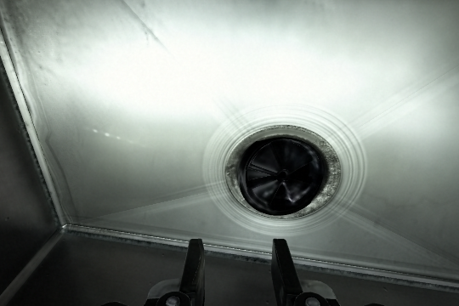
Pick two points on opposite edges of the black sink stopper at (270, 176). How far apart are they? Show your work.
Real size ≈ 8.9 cm
Endpoints: (237, 176), (323, 176)
Size in the image = 323 − 237 = 86 px
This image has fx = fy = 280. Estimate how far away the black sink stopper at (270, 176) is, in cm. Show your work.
Depth = focal length × real size / size in the image = 280 × 8.9 / 86 = 29.0 cm
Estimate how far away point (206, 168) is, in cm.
28.5
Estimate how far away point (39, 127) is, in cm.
27.9
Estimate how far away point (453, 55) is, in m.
0.203
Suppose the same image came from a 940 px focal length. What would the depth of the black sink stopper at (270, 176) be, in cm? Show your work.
Depth = focal length × real size / size in the image = 940 × 8.9 / 86 = 97.3 cm
